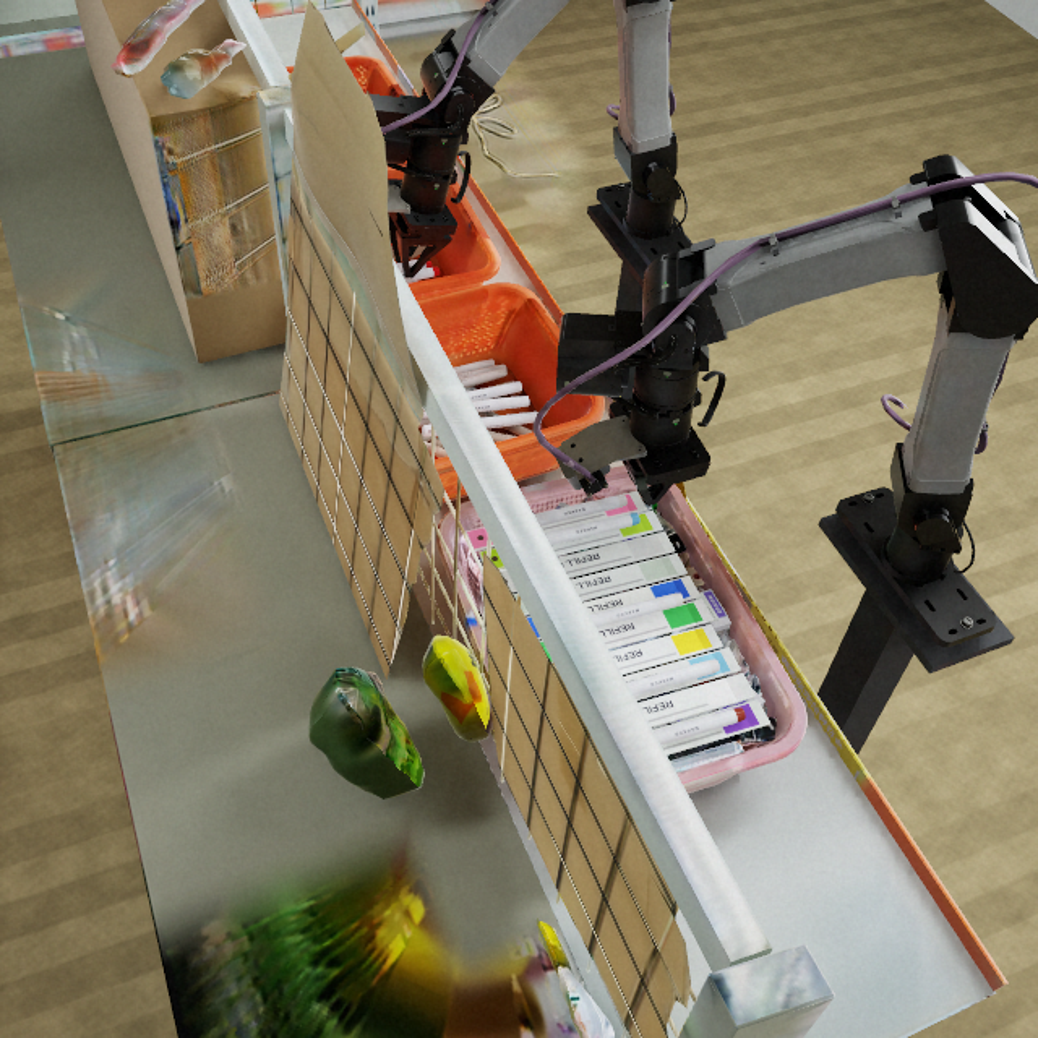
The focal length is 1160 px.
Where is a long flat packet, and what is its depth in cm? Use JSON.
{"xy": [583, 561], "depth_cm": 111.8}
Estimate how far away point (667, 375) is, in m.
1.007
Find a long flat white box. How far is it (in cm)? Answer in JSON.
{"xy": [610, 579], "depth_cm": 110.6}
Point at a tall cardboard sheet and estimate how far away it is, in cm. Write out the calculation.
Pixel: (341, 339)
Edges: (295, 57), (396, 648)
Size in pixels = √((396 − 295)² + (648 − 57)²) = 600 px
True size ≈ 52.1 cm
Distance = focal length × true size / size in pixels = 1160 × 52.1 / 600 = 100.7 cm
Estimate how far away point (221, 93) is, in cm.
118.1
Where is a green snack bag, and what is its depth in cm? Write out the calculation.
Pixel: (338, 729)
Edges: (327, 679), (393, 797)
Size in pixels = √((393 − 327)² + (797 − 679)²) = 135 px
True size ≈ 11.9 cm
Distance = focal length × true size / size in pixels = 1160 × 11.9 / 135 = 102.3 cm
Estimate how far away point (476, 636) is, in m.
1.049
